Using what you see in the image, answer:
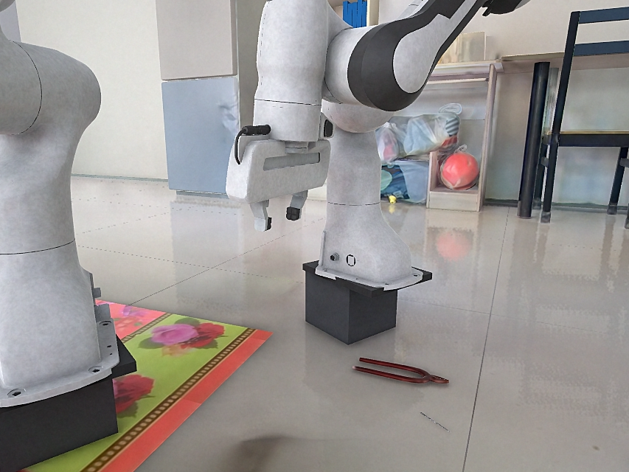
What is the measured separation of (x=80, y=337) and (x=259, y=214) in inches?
10.23

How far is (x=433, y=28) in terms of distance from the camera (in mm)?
526

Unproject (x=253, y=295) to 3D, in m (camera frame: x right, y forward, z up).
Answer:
(-0.160, 1.138, -0.155)

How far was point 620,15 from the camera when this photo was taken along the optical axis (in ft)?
5.78

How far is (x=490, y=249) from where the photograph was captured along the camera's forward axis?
63.15 inches

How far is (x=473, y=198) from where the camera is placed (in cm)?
232.2

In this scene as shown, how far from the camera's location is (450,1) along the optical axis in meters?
0.54

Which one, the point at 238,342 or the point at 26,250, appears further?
the point at 238,342

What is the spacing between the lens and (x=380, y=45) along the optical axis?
0.49 metres

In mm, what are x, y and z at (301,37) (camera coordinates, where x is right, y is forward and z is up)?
(-16, 514, 233)

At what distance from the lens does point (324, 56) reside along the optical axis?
1.797 feet

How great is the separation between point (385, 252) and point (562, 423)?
372 mm

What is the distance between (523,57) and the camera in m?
2.00

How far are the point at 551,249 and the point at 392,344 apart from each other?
101.9 centimetres

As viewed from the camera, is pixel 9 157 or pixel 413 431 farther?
pixel 413 431

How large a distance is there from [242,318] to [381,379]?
0.37 m

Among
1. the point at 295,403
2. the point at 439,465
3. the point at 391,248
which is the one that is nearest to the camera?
the point at 439,465
